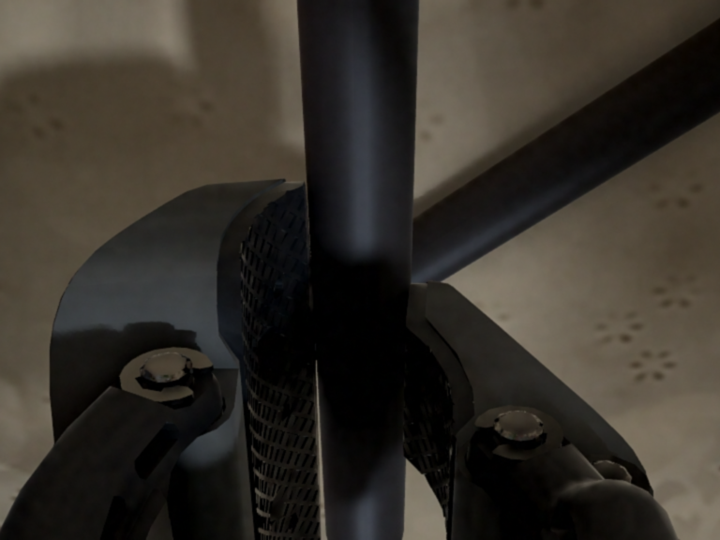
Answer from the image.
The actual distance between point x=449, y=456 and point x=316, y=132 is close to 4.2 cm.
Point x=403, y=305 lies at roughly 14.9 cm from the camera.
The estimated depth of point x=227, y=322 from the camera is 11.3 cm.
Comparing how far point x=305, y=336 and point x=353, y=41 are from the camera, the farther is point x=305, y=336.
